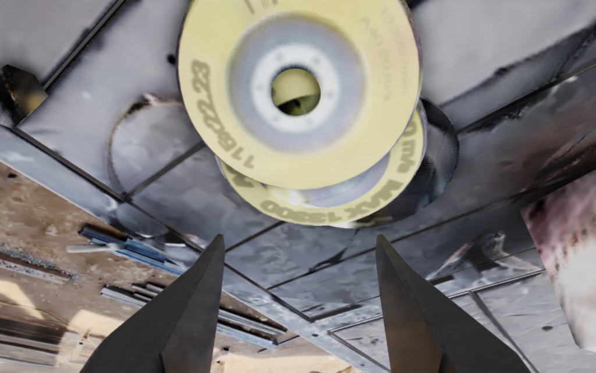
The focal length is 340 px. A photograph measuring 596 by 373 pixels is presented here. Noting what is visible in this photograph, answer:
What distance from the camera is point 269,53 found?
0.135 metres

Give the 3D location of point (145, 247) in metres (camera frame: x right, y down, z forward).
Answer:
(-0.626, 0.253, 1.378)

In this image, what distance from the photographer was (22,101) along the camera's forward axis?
0.152 meters

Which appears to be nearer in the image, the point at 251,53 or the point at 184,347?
the point at 184,347

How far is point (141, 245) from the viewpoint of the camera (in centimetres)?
136.9

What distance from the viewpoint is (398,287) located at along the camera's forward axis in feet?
0.431

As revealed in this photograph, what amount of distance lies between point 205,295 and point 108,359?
0.141 ft

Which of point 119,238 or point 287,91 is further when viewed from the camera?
point 119,238

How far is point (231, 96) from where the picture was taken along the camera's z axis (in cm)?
14.9

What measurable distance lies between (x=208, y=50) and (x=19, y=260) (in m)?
1.802

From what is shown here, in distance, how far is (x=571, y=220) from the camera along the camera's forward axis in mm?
179

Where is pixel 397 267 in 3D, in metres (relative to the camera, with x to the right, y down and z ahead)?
(0.040, 0.033, 0.135)

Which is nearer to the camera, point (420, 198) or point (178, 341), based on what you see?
point (178, 341)

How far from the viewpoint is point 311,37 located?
0.131 metres

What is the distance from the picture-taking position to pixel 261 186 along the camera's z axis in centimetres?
18.6

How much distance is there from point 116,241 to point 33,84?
1.348m

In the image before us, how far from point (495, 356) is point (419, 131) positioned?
99mm
